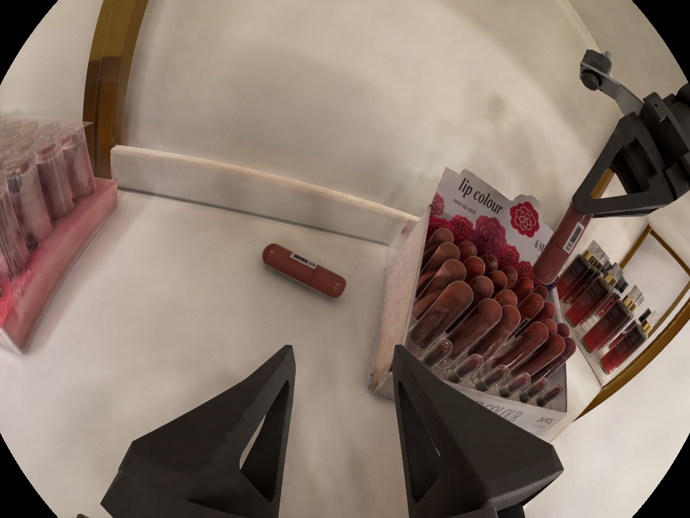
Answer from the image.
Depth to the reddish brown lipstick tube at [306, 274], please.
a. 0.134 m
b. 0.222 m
b
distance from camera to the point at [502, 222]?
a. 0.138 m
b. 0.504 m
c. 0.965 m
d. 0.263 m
d
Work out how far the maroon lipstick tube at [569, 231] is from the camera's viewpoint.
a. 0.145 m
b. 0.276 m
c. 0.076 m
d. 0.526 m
a
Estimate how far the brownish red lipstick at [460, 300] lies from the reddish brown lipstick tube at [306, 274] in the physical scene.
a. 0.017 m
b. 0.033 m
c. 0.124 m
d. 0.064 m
c
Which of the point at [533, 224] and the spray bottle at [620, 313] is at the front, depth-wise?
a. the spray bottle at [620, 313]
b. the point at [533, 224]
b
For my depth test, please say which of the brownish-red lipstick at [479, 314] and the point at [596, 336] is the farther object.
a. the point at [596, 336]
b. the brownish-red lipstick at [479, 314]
a
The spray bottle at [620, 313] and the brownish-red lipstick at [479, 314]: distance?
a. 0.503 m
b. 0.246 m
a
